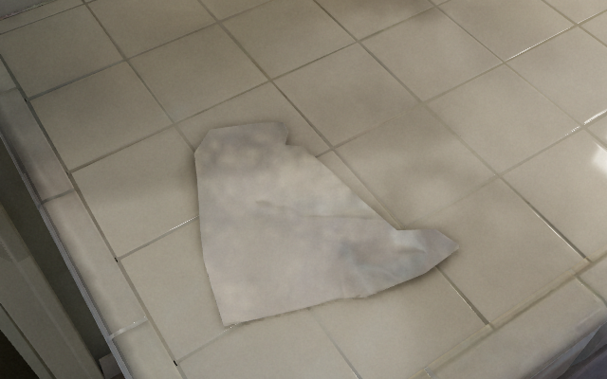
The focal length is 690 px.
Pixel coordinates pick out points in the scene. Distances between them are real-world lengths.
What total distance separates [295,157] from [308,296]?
146 millimetres

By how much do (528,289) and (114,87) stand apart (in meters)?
0.442

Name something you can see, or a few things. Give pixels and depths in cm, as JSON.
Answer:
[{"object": "white paper towel", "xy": [286, 208], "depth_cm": 60.8}]

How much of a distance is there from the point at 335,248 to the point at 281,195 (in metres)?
0.075

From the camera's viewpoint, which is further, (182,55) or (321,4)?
(321,4)

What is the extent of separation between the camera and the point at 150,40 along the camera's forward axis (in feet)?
2.462

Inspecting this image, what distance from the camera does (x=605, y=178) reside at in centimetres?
64.1

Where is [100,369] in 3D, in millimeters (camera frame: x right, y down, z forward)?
(-422, 373, 1440)

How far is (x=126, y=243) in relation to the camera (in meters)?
0.593

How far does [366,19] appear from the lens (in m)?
0.775

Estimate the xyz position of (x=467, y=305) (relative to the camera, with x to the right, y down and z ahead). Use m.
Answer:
(0.132, 0.094, 0.561)

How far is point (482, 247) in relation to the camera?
0.594 meters

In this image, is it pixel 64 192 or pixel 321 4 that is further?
pixel 321 4

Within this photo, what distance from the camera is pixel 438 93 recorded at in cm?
70.6

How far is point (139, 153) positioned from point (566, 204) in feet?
1.293

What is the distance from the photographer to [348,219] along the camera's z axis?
0.604 metres

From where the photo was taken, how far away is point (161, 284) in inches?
22.42

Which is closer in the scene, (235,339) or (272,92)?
(235,339)
